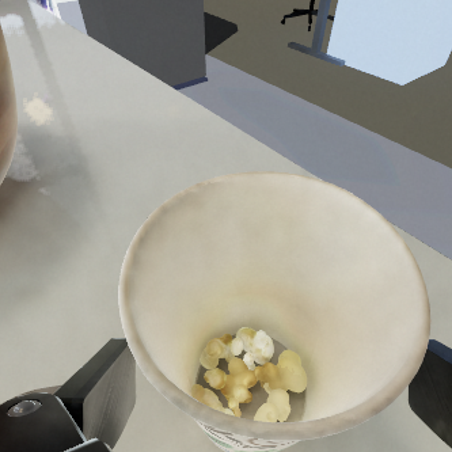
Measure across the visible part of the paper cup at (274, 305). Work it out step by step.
Physical size ≈ 8.0 cm
Edges: (131, 353), (415, 259)
Apparent size = √((415 − 131)² + (353 − 259)²) = 299 px
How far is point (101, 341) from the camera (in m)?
0.191
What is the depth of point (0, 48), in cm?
19.9
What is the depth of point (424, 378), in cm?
9.4
